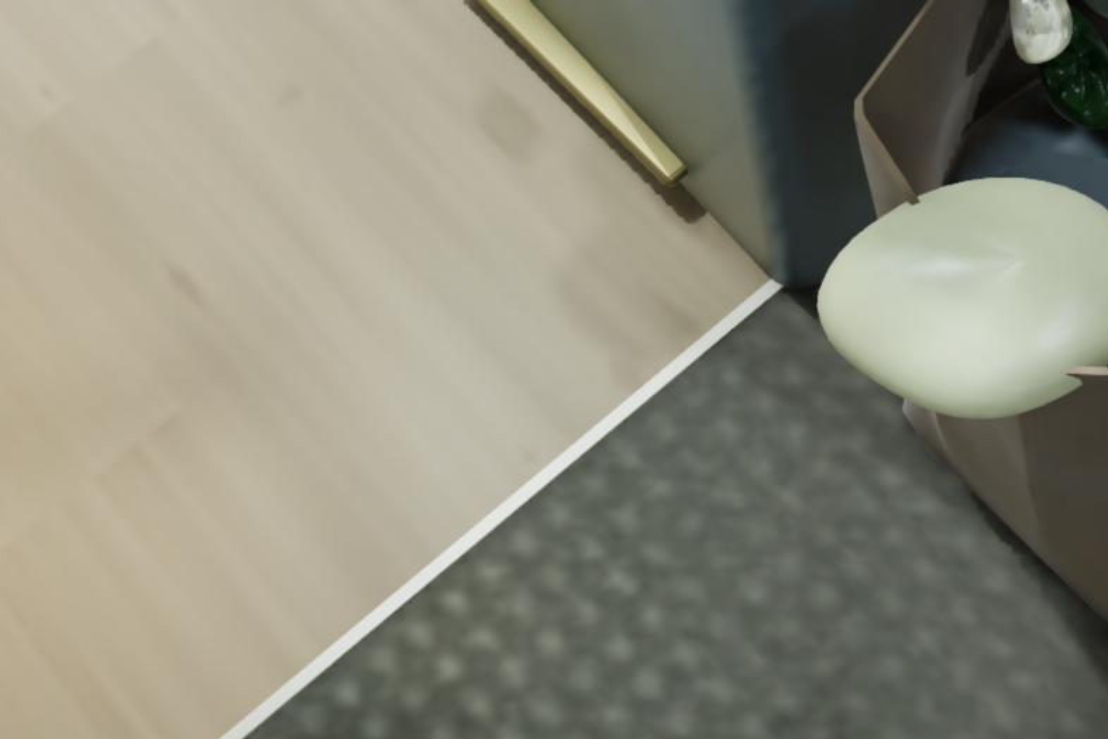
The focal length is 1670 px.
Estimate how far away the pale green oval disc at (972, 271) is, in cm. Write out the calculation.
Actual size ≈ 8.2 cm
Opposite edges: (932, 190), (1040, 406)
Size in the image = √((1040 − 932)² + (406 − 190)²) = 241 px
Depth = focal length × actual size / size in the image = 1670 × 8.2 / 241 = 56.8 cm
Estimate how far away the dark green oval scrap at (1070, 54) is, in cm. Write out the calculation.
Actual size ≈ 2.8 cm
Opposite edges: (1039, 75), (1099, 36)
Size in the image = √((1099 − 1039)² + (75 − 36)²) = 72 px
Depth = focal length × actual size / size in the image = 1670 × 2.8 / 72 = 64.9 cm
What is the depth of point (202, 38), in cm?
109.3
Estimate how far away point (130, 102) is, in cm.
108.1
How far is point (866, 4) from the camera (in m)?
0.756
